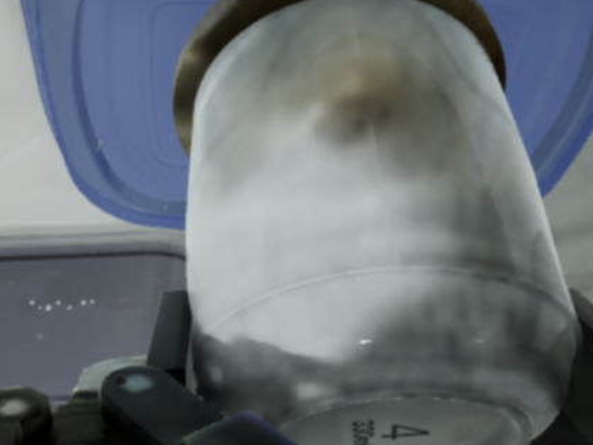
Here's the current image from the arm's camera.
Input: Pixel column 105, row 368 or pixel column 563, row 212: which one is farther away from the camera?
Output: pixel column 563, row 212
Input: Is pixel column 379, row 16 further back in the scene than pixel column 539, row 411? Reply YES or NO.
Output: YES
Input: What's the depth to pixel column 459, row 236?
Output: 12.1 centimetres
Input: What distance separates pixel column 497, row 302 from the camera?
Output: 11.9 centimetres
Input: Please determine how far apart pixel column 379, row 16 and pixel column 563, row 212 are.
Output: 13.2 centimetres
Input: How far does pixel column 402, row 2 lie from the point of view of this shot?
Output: 16.1 centimetres
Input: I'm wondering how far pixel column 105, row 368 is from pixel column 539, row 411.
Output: 8.0 centimetres
